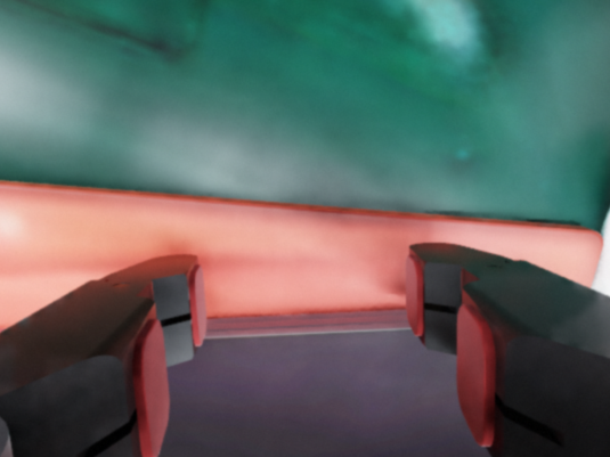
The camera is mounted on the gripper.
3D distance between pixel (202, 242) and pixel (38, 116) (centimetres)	10.9
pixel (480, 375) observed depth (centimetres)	10.1
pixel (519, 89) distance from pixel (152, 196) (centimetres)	20.2
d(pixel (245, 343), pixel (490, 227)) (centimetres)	14.5
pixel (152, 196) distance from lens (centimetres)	20.5
